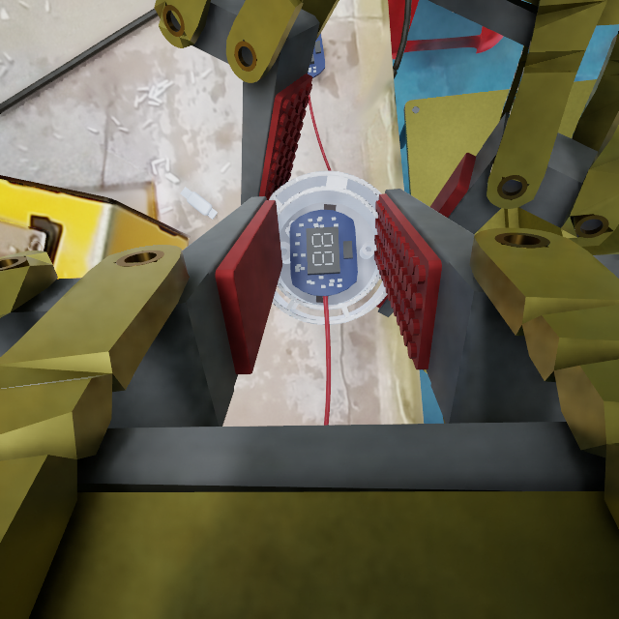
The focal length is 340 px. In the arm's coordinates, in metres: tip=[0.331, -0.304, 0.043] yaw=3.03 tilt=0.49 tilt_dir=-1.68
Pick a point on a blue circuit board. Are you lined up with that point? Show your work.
Blue circuit board: pixel (318, 237)
Going straight down, the gripper lands at: (326, 240)
Offset right in the picture ≈ -0.003 m
Offset up in the picture ≈ 0.001 m
Picture right, in the arm's axes = (cos(yaw), sin(yaw)) = (cos(3.03), sin(3.03)) = (-0.994, 0.111)
Picture up, in the arm's axes = (-sin(yaw), cos(yaw)) = (-0.111, -0.994)
Move = offset right × picture right + offset up × picture up = -0.003 × (-0.994, 0.111) + 0.001 × (-0.111, -0.994) = (0.003, -0.001) m
Target = tip + move = (0.331, -0.304) + (0.003, -0.001) = (0.334, -0.305) m
Length of the move = √(0.003² + (-0.001)²) = 0.003 m
Lined up (within 0.02 m)? 0.003 < 0.02, so yes
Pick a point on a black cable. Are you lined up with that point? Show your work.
Black cable: pixel (79, 59)
Going straight down, the gripper lands at: (326, 240)
Offset right in the picture ≈ -0.139 m
Offset up in the picture ≈ 0.123 m
Picture right, in the arm's axes = (cos(yaw), sin(yaw)) = (cos(3.03), sin(3.03)) = (-0.994, 0.111)
Picture up, in the arm's axes = (-sin(yaw), cos(yaw)) = (-0.111, -0.994)
Move = offset right × picture right + offset up × picture up = -0.139 × (-0.994, 0.111) + 0.123 × (-0.111, -0.994) = (0.125, -0.138) m
Target = tip + move = (0.331, -0.304) + (0.125, -0.138) = (0.456, -0.442) m
Length of the move = √(0.125² + (-0.138)²) = 0.186 m
Lined up (within 0.02 m)? 0.186 ≥ 0.02, so no
